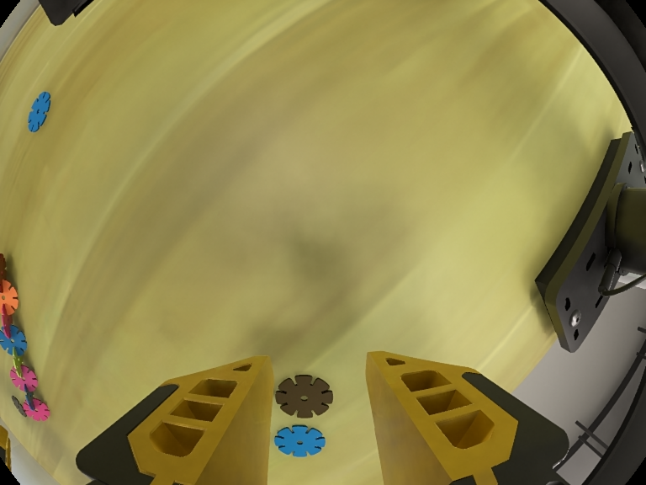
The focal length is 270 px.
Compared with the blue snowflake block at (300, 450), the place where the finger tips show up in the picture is higher.
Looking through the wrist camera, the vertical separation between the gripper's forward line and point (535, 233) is 3.0 cm up.
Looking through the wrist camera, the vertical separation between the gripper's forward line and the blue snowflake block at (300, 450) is 10.7 cm down.
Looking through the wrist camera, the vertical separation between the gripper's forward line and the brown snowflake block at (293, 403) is 6.2 cm down.
